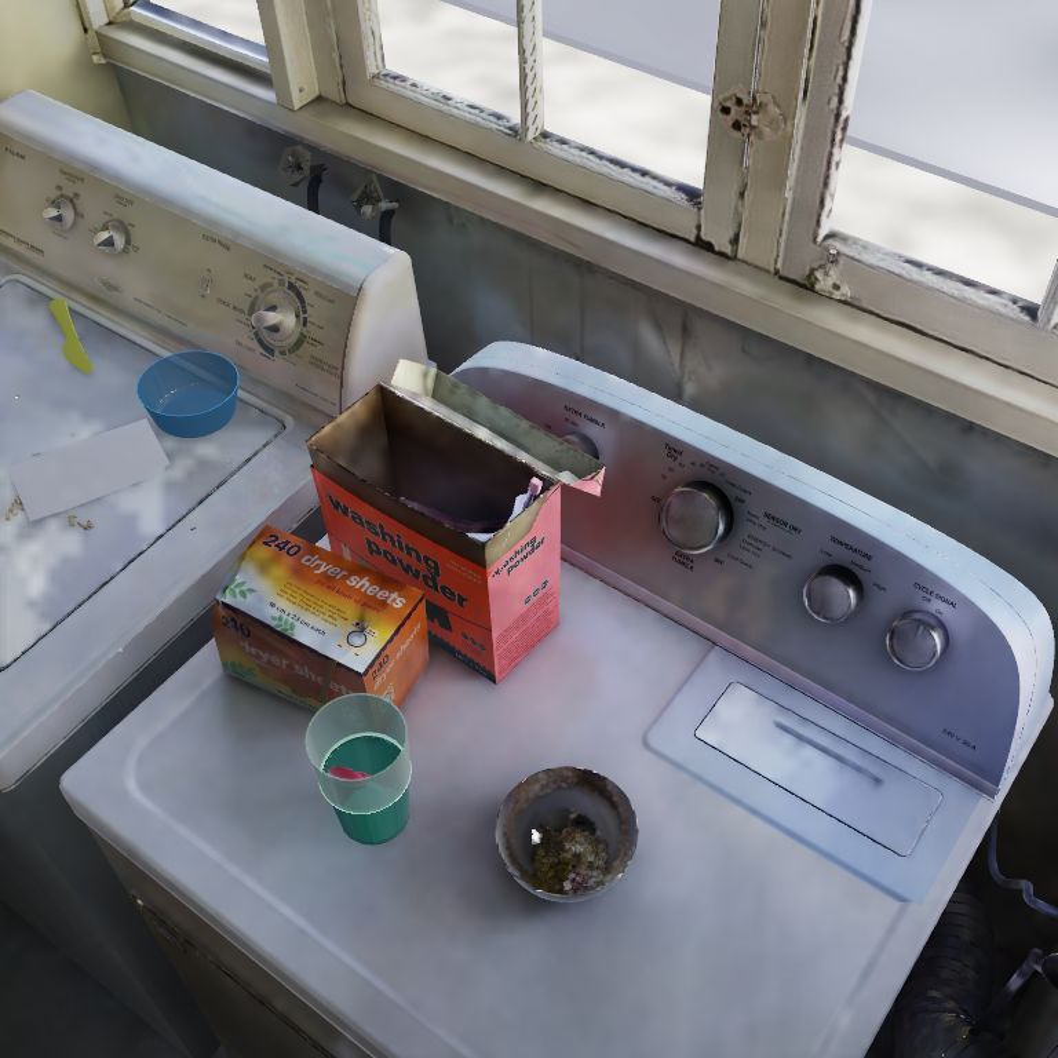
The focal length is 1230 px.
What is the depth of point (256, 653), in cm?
118.1
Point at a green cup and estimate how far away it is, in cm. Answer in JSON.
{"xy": [382, 745], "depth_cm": 112.4}
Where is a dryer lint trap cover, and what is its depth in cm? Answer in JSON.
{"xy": [770, 748], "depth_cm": 118.0}
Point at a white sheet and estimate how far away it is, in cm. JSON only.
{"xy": [43, 484], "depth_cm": 142.3}
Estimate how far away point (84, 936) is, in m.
1.64
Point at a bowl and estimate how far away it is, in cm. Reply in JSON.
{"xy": [558, 807], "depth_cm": 113.0}
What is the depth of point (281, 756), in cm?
119.1
